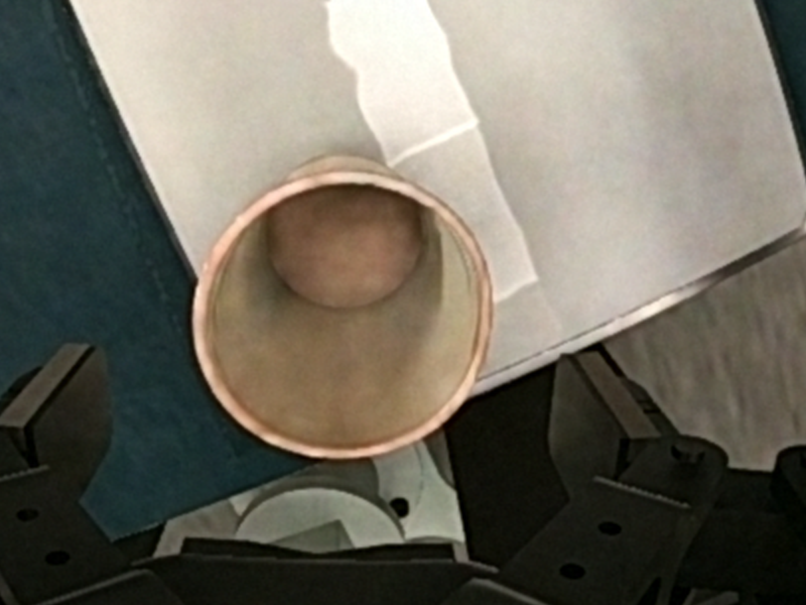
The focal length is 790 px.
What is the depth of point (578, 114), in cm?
25.6
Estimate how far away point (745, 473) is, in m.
0.100
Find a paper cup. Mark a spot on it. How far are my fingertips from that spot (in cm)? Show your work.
Where the fingertips would meet: at (330, 386), depth ≈ 15.0 cm
Paper cup: at (370, 350), depth ≈ 23.7 cm
Ahead = object depth − fingertip depth = 23.7 − 15.0 = 8.7 cm
Right of the fingertips ≈ 1.2 cm
Down from the fingertips ≈ 0.9 cm
Distance = √(ahead² + right² + down²) = √(8.7² + 1.2² + 0.9²) = 8.8 cm
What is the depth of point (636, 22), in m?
0.249
